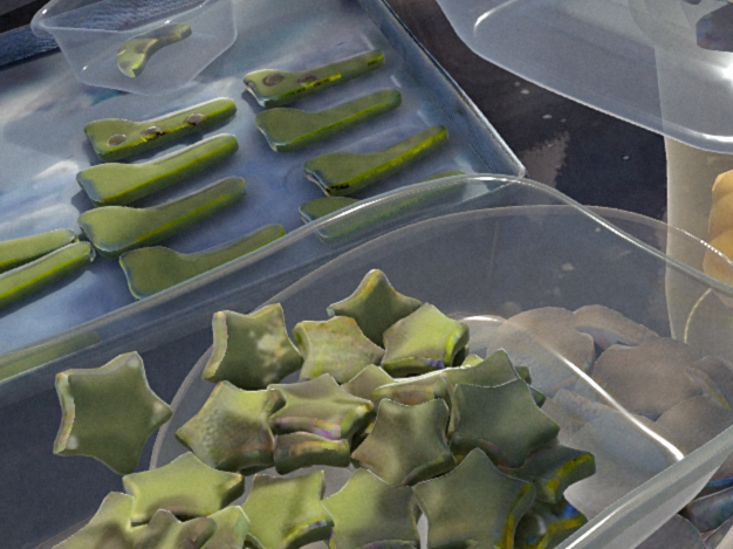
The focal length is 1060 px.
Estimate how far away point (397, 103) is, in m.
0.503
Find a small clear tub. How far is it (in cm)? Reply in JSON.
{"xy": [152, 42], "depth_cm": 52.7}
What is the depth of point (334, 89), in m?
0.529
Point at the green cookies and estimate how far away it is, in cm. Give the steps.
Location: (437, 399)
Edge pixels: (61, 423), (555, 423)
Size in pixels = 555 - 61 = 494 px
True size ~ 11.1 cm
Distance from the camera = focal length * true size / size in pixels = 1060 * 11.1 / 494 = 23.8 cm
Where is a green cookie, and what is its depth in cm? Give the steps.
Location: (149, 222)
Edge pixels: (88, 237), (238, 201)
Size in pixels = sqrt((238 - 88)**2 + (237 - 201)**2) = 154 px
True size ~ 6.3 cm
Distance from the camera = focal length * true size / size in pixels = 1060 * 6.3 / 154 = 43.4 cm
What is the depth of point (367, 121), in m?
0.501
